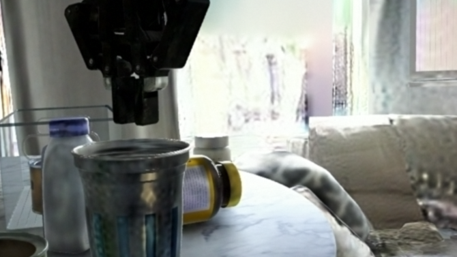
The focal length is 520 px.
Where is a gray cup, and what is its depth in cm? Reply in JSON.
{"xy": [129, 178], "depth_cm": 37.4}
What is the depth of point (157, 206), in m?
0.39
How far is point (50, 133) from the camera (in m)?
0.53
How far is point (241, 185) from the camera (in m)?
0.62
